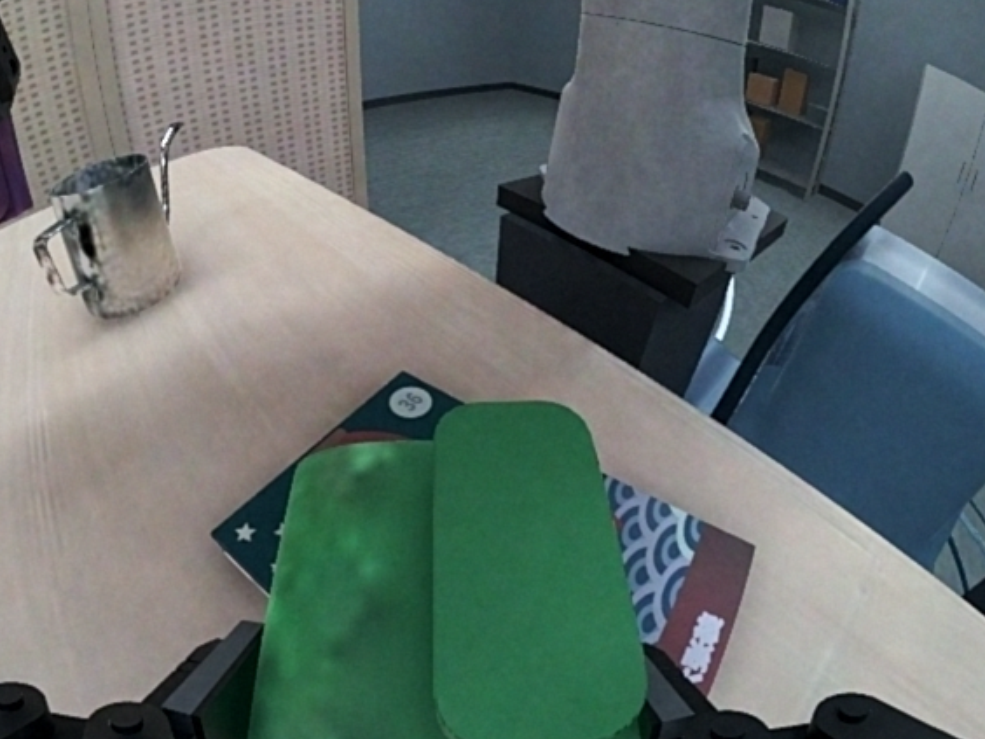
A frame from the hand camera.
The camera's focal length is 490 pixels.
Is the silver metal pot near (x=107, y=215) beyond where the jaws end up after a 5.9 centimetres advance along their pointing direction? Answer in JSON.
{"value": true}

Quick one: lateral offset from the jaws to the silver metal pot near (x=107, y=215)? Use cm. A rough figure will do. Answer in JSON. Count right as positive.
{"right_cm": -18}

